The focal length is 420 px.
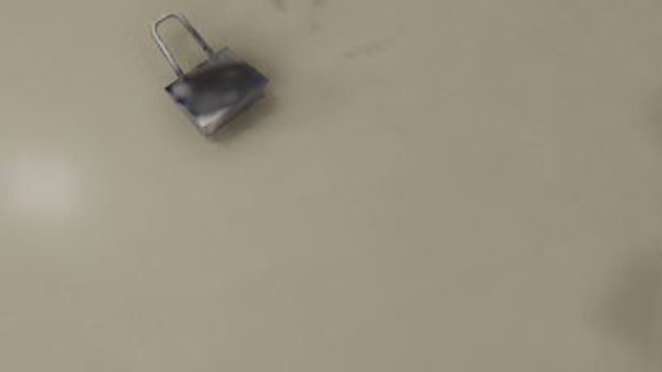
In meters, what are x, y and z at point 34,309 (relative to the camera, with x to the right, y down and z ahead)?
(-0.053, 0.022, 0.072)

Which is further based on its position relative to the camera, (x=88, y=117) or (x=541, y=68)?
(x=541, y=68)

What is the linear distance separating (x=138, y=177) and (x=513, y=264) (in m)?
0.082

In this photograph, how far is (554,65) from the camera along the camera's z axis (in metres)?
0.110

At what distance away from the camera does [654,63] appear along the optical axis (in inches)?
4.65

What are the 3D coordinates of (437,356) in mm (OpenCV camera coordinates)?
(22, 36, 89)

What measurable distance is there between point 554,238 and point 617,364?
0.031m

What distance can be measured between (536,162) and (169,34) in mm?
87

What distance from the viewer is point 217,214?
0.083 m

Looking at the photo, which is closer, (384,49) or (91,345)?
(91,345)

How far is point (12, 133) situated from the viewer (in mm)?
76

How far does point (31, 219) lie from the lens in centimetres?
7.4

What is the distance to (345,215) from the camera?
9.0 centimetres

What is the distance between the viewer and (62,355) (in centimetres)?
7.2

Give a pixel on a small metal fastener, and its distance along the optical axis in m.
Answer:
[233, 88], 0.082 m

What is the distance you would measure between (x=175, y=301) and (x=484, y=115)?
7.9 cm

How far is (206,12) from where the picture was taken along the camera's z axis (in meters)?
0.091
